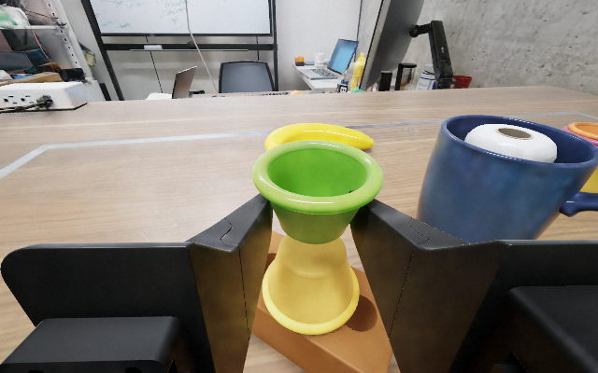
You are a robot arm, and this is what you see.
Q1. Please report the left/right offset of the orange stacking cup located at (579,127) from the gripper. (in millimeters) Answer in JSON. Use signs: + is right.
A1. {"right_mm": 334}

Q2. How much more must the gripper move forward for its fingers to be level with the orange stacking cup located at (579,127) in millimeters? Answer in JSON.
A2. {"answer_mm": 184}

